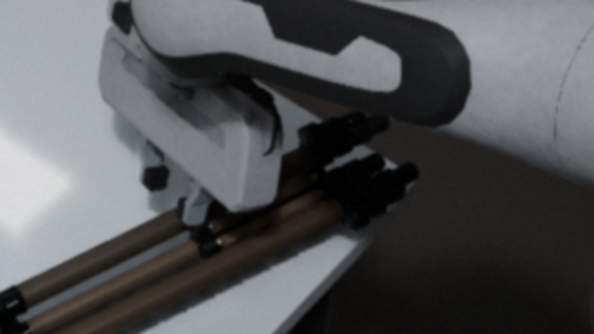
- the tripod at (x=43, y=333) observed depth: 1.17m.
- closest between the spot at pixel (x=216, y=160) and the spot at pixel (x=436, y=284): The spot at pixel (x=216, y=160).
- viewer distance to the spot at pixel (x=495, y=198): 2.23m.
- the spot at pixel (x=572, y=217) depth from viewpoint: 2.22m.
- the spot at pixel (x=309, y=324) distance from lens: 1.40m.
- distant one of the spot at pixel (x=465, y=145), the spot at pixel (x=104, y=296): The spot at pixel (x=465, y=145).
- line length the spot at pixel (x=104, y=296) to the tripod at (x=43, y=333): 0.06m.
